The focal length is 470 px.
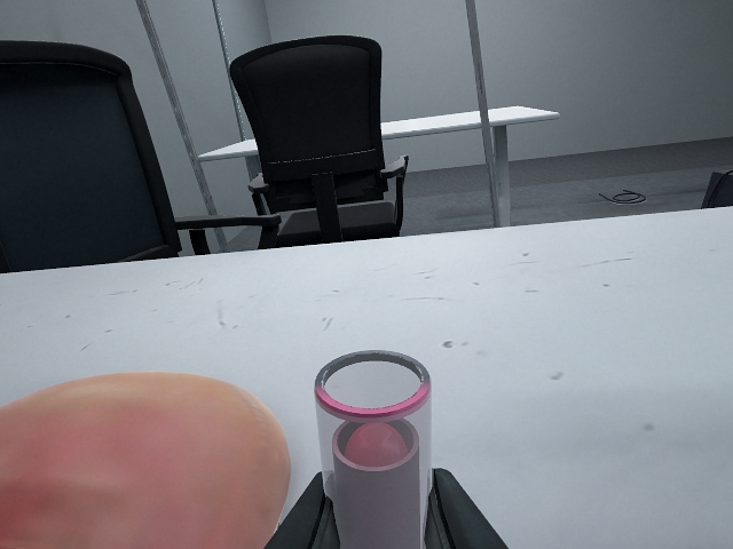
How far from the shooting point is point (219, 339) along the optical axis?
1.035 ft

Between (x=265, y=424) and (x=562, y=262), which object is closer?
(x=265, y=424)

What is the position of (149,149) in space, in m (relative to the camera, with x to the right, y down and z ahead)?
(-0.517, -0.299, 1.112)

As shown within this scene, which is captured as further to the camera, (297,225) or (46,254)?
(297,225)

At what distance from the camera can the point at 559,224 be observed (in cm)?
45.8

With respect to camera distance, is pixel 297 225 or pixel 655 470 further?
pixel 297 225

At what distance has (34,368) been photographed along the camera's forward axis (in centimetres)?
30.7

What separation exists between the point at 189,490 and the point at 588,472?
0.460 ft

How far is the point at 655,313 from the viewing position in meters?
0.28

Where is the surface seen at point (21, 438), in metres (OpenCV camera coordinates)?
(-0.105, 0.050, 0.142)

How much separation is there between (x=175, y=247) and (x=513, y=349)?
1101mm

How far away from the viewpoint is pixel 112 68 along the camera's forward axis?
1.05m

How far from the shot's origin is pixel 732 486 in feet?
0.54

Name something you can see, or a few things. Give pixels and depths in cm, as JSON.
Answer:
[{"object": "cosmetic tube", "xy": [375, 406], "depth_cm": 6.9}, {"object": "office chair", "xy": [286, 96], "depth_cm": 145.6}]

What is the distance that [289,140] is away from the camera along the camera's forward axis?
1.53m

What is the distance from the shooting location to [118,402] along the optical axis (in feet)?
0.53

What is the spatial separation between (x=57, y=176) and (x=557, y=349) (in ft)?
3.53

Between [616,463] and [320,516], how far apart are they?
0.15 meters
